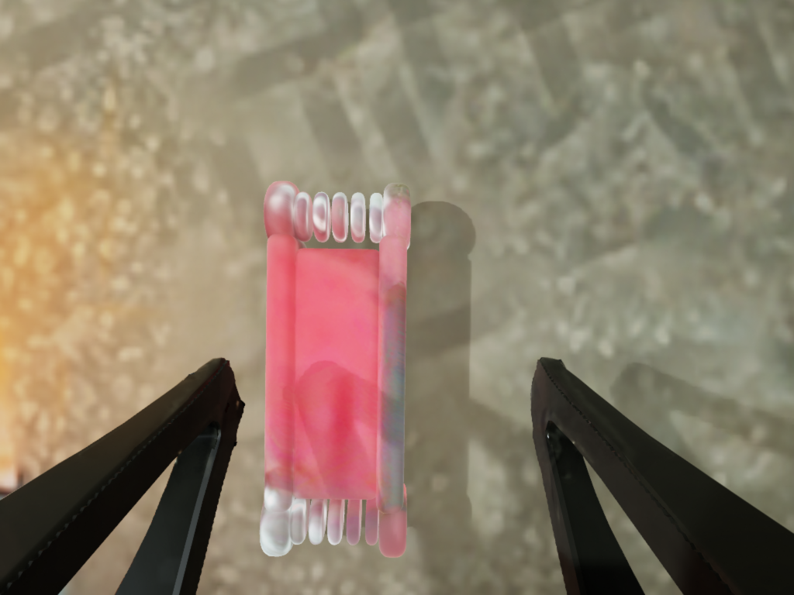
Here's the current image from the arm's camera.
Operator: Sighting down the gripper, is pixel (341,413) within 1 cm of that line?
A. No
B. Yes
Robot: A
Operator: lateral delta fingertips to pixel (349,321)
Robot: 1.0 cm to the left
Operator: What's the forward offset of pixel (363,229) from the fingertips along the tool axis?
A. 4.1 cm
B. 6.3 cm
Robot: A
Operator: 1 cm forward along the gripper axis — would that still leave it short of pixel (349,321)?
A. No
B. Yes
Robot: B
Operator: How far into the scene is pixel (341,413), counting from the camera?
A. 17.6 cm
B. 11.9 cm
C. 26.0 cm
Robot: B
